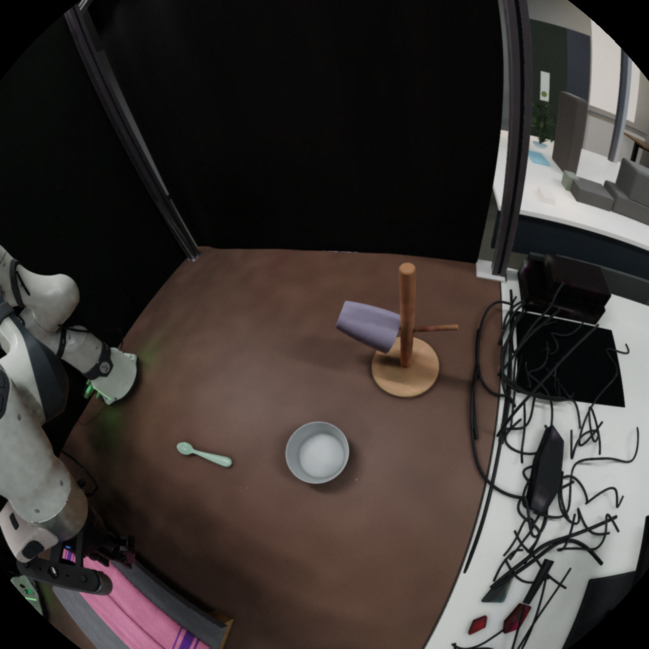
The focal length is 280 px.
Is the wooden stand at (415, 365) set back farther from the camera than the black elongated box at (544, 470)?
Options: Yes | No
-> Yes
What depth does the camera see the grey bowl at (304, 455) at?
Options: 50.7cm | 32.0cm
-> 50.7cm
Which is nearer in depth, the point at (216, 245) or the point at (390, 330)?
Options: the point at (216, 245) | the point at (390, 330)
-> the point at (390, 330)
